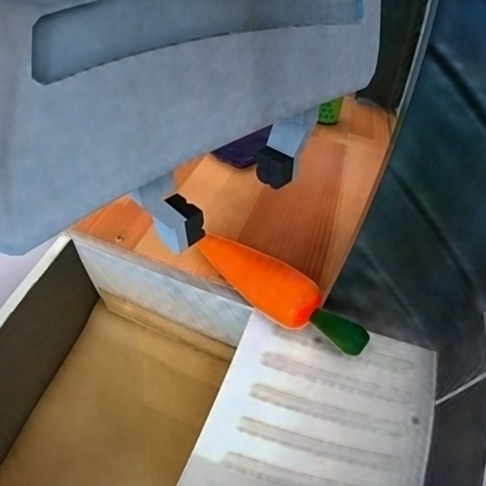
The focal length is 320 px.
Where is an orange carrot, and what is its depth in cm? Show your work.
Position in the image: (288, 309)
Edges: (266, 316), (297, 270)
Apparent span = √((297 − 266)² + (316 − 270)²) = 55 px
True span ≈ 2.8 cm
Distance from the camera = focal length × true span / apparent span = 320 × 2.8 / 55 = 16.3 cm
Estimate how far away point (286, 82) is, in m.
0.108
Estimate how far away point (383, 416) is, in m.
0.135
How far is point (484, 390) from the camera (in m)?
0.099
